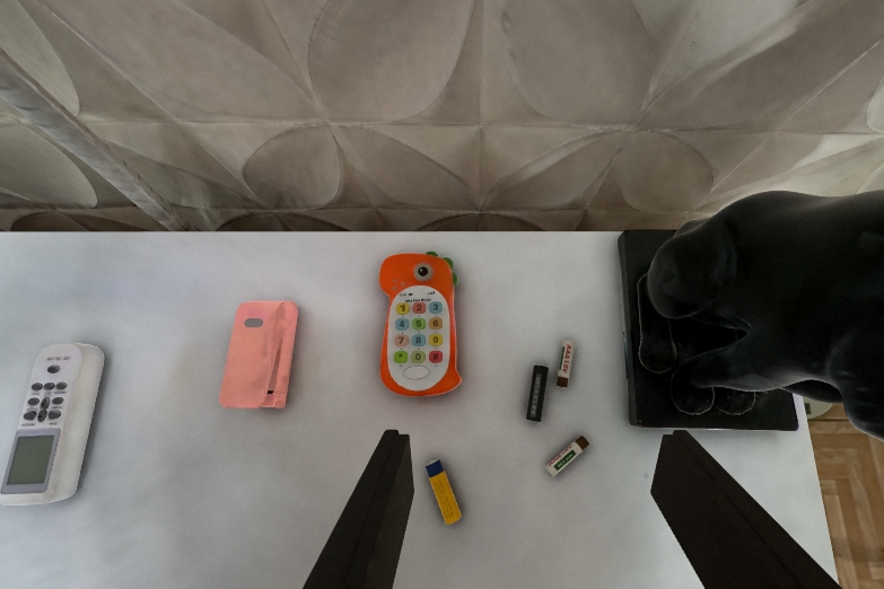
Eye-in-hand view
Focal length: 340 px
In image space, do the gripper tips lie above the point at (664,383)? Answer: No.
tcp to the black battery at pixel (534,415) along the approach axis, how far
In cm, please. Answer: Around 16.6 centimetres.
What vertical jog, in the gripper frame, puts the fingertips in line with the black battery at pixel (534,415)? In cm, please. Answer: Down: 10.3 centimetres.
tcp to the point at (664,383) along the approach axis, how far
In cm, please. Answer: Around 17.9 centimetres.
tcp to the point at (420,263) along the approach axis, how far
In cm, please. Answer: Around 23.3 centimetres.
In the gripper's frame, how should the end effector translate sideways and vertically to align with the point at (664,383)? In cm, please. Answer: Right: 14.5 centimetres, then down: 7.8 centimetres.
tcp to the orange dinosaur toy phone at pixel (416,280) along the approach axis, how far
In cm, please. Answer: Around 22.4 centimetres.
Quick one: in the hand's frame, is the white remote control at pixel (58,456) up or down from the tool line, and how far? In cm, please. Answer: Down: 12.6 centimetres.
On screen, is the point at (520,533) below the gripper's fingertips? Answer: Yes.
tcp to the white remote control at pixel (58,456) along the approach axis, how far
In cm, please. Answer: Around 14.2 centimetres.
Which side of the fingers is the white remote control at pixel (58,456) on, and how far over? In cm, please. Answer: Left: 36.5 centimetres.
